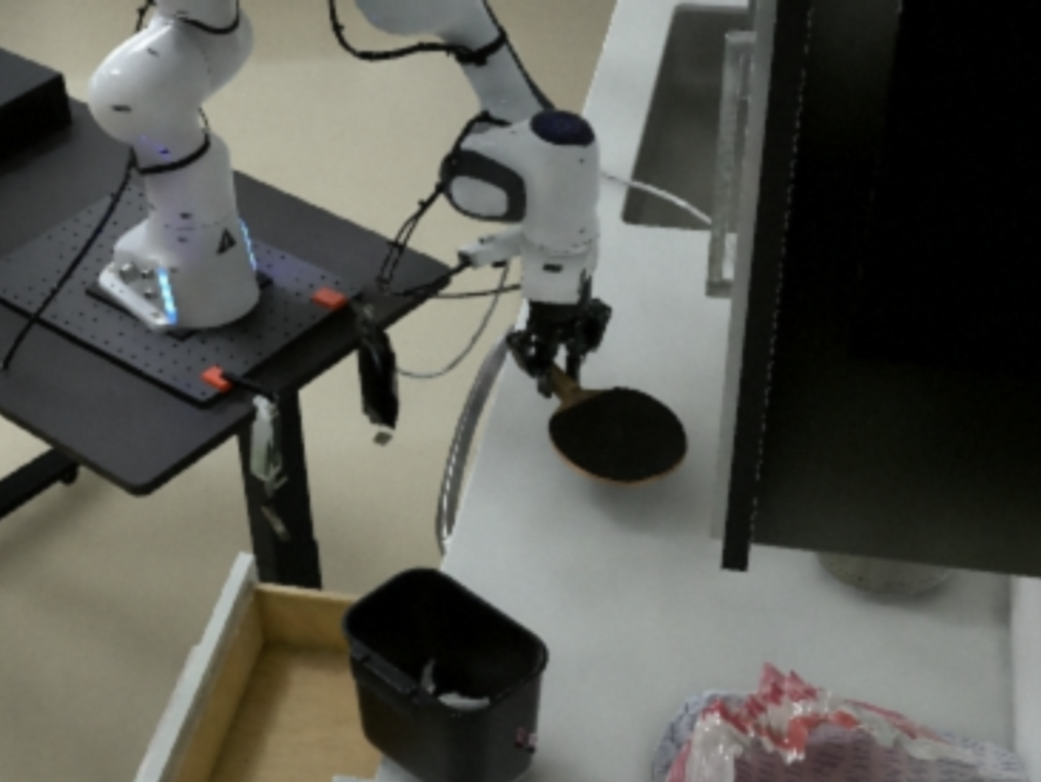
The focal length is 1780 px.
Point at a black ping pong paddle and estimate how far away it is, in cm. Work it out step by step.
Pixel: (590, 425)
Endpoints: (551, 415), (684, 456)
Span in pixels = sqrt((684 - 551)^2 + (456 - 415)^2) = 139 px
Actual span ≈ 16.5 cm
Distance from the camera = focal length * actual span / span in pixels = 1780 * 16.5 / 139 = 211.3 cm
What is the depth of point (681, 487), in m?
2.091
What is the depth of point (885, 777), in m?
1.707
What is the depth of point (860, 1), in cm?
102.9
